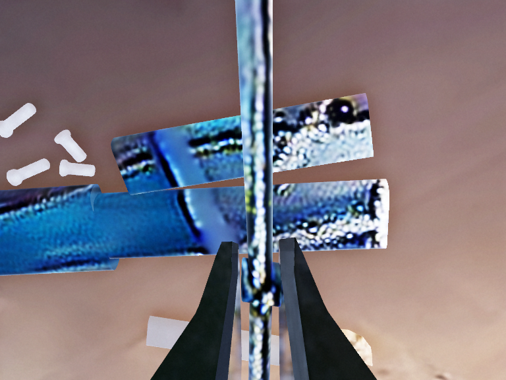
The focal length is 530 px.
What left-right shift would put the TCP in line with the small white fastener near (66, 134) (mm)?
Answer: Left: 55 mm
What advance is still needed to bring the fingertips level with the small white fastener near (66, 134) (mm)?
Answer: Approximately 20 mm
